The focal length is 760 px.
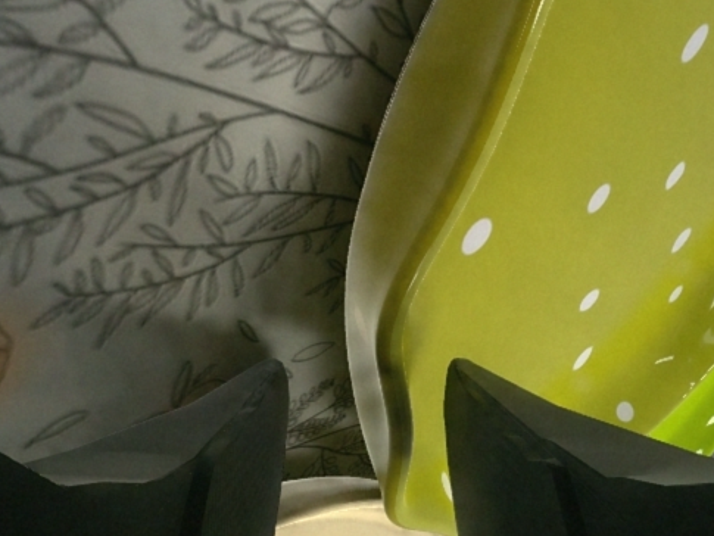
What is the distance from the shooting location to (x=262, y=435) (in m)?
0.10

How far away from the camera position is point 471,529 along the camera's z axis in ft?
0.34

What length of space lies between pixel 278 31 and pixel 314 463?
0.09 m

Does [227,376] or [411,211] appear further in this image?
[227,376]

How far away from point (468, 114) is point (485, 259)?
0.05 meters

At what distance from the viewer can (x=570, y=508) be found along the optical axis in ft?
0.20

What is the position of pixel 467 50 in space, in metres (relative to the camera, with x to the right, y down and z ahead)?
(0.013, -0.026, 0.091)

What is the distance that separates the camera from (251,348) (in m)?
0.12

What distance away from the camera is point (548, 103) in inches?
4.79

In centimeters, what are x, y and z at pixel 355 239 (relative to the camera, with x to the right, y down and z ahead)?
(0.0, -0.4, 11.0)

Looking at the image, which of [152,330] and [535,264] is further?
[535,264]

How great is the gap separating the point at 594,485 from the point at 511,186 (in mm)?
77

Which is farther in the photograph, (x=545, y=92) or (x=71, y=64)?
(x=545, y=92)

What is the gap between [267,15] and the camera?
90 millimetres

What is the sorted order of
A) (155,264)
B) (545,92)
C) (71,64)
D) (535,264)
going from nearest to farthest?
(71,64) → (155,264) → (545,92) → (535,264)

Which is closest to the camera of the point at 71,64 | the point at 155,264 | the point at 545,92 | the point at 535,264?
the point at 71,64

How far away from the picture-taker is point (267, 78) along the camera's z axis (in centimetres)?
9.5

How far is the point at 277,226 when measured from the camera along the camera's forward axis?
0.11 m

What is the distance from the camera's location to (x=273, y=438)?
0.11m

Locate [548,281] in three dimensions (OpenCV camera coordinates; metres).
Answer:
(0.039, 0.003, 0.158)

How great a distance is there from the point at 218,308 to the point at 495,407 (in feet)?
0.14

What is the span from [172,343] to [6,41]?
4.9cm

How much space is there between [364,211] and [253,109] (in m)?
0.02
